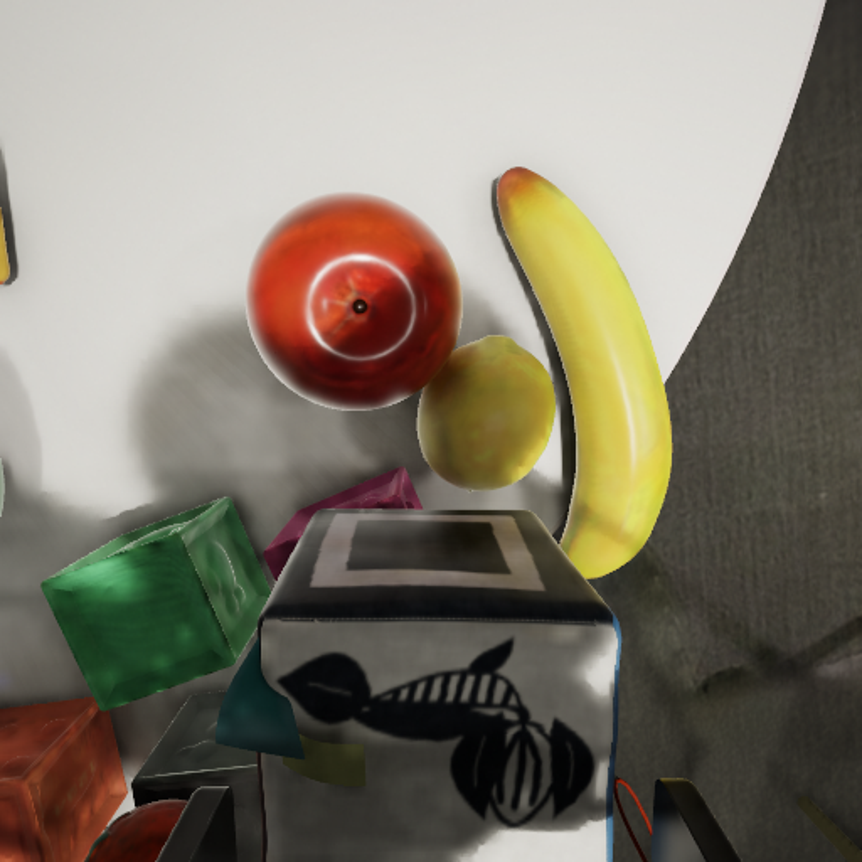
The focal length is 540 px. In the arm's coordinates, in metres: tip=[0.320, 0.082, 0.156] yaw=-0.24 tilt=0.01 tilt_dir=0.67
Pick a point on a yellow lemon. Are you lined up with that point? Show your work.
Yellow lemon: at (505, 386)
Where the gripper would land: (437, 618)
Gap right in the picture ≈ 0.024 m
Gap up in the picture ≈ 0.084 m
Picture right, in the arm's axes = (cos(yaw), sin(yaw)) = (cos(-0.24), sin(-0.24)) = (0.971, -0.238)
Picture up, in the arm's axes = (-sin(yaw), cos(yaw)) = (0.238, 0.971)
Move = gap right · picture right + gap up · picture up = 0.024 · (0.971, -0.238) + 0.084 · (0.238, 0.971) = (0.043, 0.076) m
Goal = tip + move = (0.320, 0.082) + (0.043, 0.076) = (0.363, 0.158) m
Length of the move = √(0.043² + 0.076²) = 0.087 m
Lined up (within 0.02 m)? 0.087 ≥ 0.02, so no
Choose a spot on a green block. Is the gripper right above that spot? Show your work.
Green block: at (189, 561)
Where the gripper would land: (437, 618)
Gap right in the picture ≈ -0.089 m
Gap up in the picture ≈ 0.022 m
Picture right, in the arm's axes = (cos(yaw), sin(yaw)) = (cos(-0.24), sin(-0.24)) = (0.971, -0.238)
Picture up, in the arm's axes = (-sin(yaw), cos(yaw)) = (0.238, 0.971)
Move = gap right · picture right + gap up · picture up = -0.089 · (0.971, -0.238) + 0.022 · (0.238, 0.971) = (-0.081, 0.043) m
Goal = tip + move = (0.320, 0.082) + (-0.081, 0.043) = (0.239, 0.125) m
Length of the move = √((-0.081)² + 0.043²) = 0.092 m
Lined up (within 0.02 m)? 0.092 ≥ 0.02, so no
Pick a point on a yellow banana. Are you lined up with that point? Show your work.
Yellow banana: at (633, 472)
Where the gripper would land: (437, 618)
Gap right in the picture ≈ 0.073 m
Gap up in the picture ≈ 0.051 m
Picture right, in the arm's axes = (cos(yaw), sin(yaw)) = (cos(-0.24), sin(-0.24)) = (0.971, -0.238)
Picture up, in the arm's axes = (-sin(yaw), cos(yaw)) = (0.238, 0.971)
Move = gap right · picture right + gap up · picture up = 0.073 · (0.971, -0.238) + 0.051 · (0.238, 0.971) = (0.083, 0.032) m
Goal = tip + move = (0.320, 0.082) + (0.083, 0.032) = (0.403, 0.114) m
Length of the move = √(0.083² + 0.032²) = 0.089 m
Lined up (within 0.02 m)? 0.089 ≥ 0.02, so no
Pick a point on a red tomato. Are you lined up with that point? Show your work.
Red tomato: at (322, 288)
Where the gripper would land: (437, 618)
Gap right in the picture ≈ -0.035 m
Gap up in the picture ≈ 0.114 m
Picture right, in the arm's axes = (cos(yaw), sin(yaw)) = (cos(-0.24), sin(-0.24)) = (0.971, -0.238)
Picture up, in the arm's axes = (-sin(yaw), cos(yaw)) = (0.238, 0.971)
Move = gap right · picture right + gap up · picture up = -0.035 · (0.971, -0.238) + 0.114 · (0.238, 0.971) = (-0.007, 0.119) m
Goal = tip + move = (0.320, 0.082) + (-0.007, 0.119) = (0.313, 0.201) m
Length of the move = √((-0.007)² + 0.119²) = 0.119 m
Lined up (within 0.02 m)? 0.119 ≥ 0.02, so no
